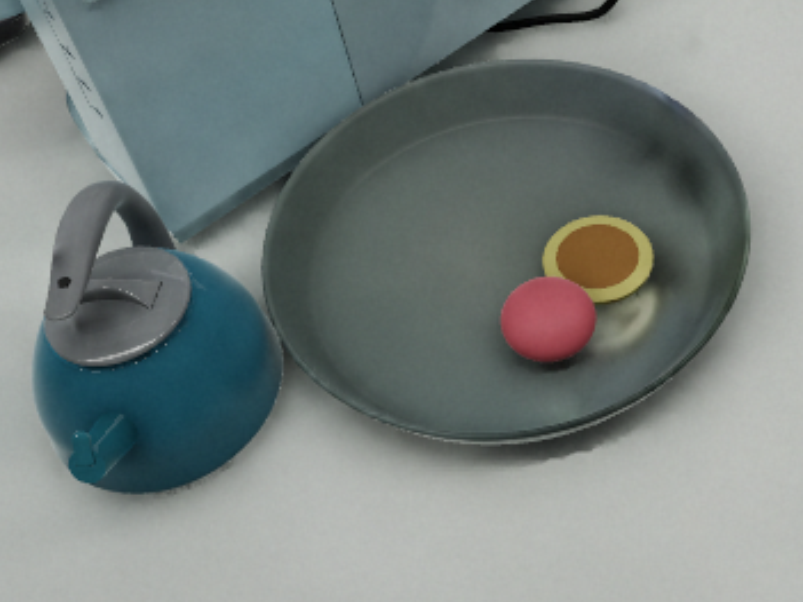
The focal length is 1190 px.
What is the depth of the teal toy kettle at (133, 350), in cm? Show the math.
Real size: about 11.3 cm
Edge pixels: (52, 444), (211, 263)
Size in the image = sqrt((211 - 52)^2 + (444 - 263)^2) = 241 px
Distance from the camera = focal length * real size / size in the image = 1190 * 11.3 / 241 = 55.8 cm
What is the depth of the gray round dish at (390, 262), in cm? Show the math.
Real size: about 25.6 cm
Edge pixels: (263, 251), (750, 251)
Size in the image = 750 - 263 = 487 px
Distance from the camera = focal length * real size / size in the image = 1190 * 25.6 / 487 = 62.6 cm
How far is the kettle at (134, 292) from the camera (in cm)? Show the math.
Real size: about 6.9 cm
Edge pixels: (77, 363), (169, 251)
Size in the image = sqrt((169 - 77)^2 + (363 - 251)^2) = 145 px
Distance from the camera = focal length * real size / size in the image = 1190 * 6.9 / 145 = 56.6 cm
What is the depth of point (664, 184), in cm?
66.1
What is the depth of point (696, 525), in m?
0.527
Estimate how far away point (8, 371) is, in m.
0.640
